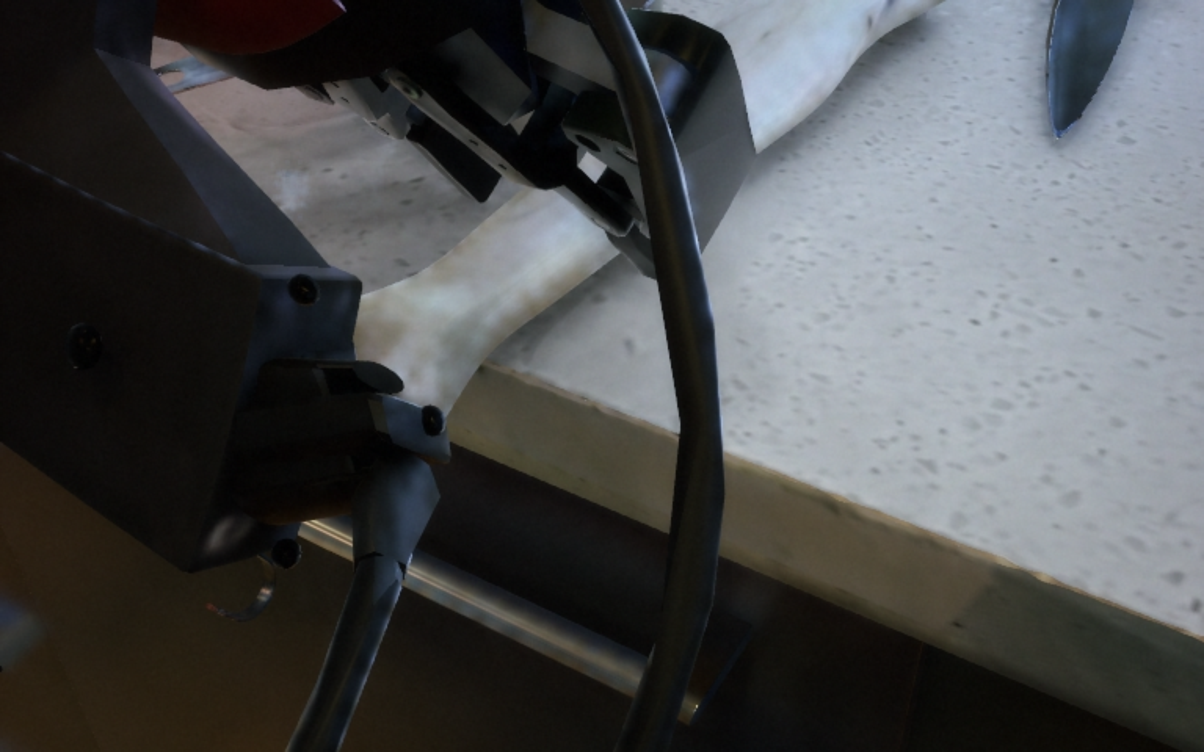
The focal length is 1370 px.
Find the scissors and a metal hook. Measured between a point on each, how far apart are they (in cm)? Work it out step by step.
Scissors: at (1087, 22), depth ≈ 45.0 cm
Metal hook: at (271, 574), depth ≈ 45.8 cm
Difference in the image plane ≈ 32.6 cm
Depth difference = 45.8 - 45.0 = 0.8 cm
Total distance = √(difference in the image plane² + depth difference²) = √(32.6² + 0.8²) = 32.6 cm
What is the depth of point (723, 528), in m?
0.326
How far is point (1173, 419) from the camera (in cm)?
31.6
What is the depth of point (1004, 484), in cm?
30.1
